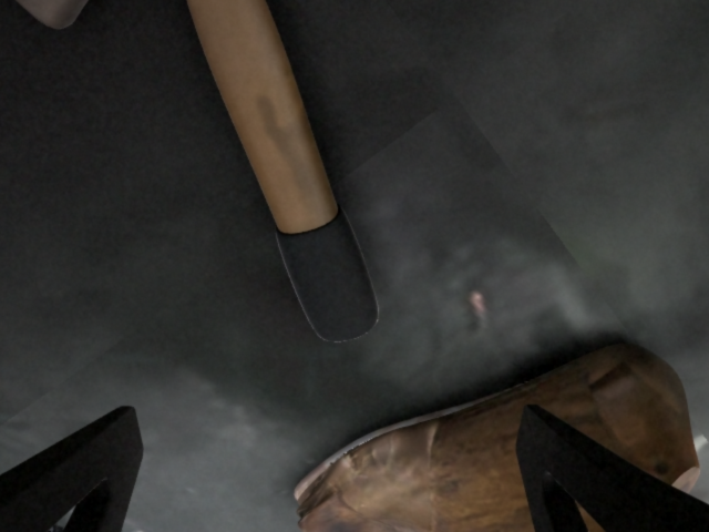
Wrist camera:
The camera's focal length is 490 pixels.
> Depth estimate for the hammer near (316, 217), please. Tell me briefly.
Close to 19.5 centimetres.
> Estimate depth: pixel (682, 269). Tell me briefly.
It's roughly 24.5 centimetres from the lens.
> Say the depth of pixel (478, 276). Tell me briefly.
Depth: 24.3 centimetres.
> Give the depth of pixel (126, 36) relative to the camera. Tell me briefly.
17.7 centimetres, roughly.
> Farther one, pixel (134, 377) or pixel (695, 243)? Tell me briefly.
Pixel (134, 377).
